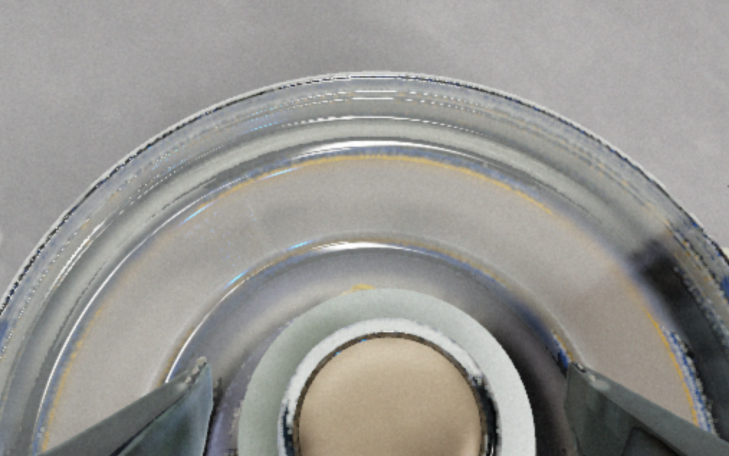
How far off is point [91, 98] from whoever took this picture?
That's 37.7 cm.
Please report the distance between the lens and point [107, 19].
Point [107, 19] sits about 39.8 cm away.
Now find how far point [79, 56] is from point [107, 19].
About 3.1 cm.
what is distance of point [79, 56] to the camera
It's roughly 38.8 cm from the lens.
